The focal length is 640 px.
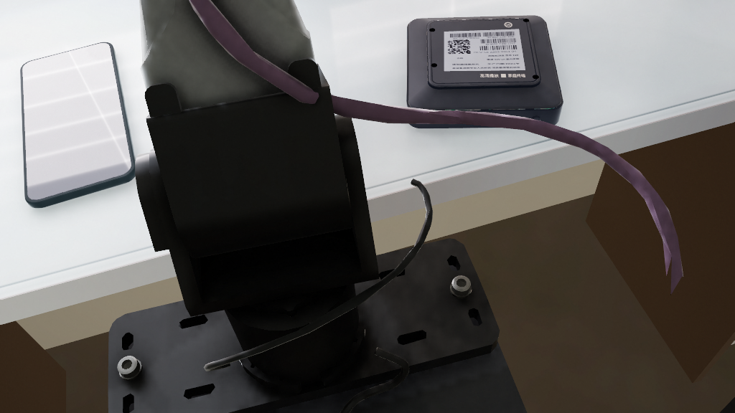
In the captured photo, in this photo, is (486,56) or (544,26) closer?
(486,56)

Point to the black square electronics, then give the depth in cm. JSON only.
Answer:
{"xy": [477, 69], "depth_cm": 46.5}

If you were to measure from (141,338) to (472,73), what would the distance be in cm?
28.3

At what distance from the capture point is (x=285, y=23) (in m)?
0.227

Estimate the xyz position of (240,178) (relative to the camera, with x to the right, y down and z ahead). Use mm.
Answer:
(-47, -10, 238)

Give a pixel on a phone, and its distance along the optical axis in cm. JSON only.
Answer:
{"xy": [89, 95], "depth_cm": 50.2}

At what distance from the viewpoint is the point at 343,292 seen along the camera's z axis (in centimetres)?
28.4

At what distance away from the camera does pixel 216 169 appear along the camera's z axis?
0.236 m

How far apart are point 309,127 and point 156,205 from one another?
7.0 cm

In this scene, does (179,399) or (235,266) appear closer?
(235,266)

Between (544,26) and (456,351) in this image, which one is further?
(544,26)

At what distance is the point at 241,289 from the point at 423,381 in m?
0.129

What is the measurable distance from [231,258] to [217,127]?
2.83 inches

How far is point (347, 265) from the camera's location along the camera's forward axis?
275 millimetres

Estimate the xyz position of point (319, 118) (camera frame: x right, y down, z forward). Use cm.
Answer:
(-1.7, -3.2, 23.5)

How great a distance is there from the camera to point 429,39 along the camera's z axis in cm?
49.0

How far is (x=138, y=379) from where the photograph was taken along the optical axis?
326mm

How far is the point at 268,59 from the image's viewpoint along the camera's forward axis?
0.229m

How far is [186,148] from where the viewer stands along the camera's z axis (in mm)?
232
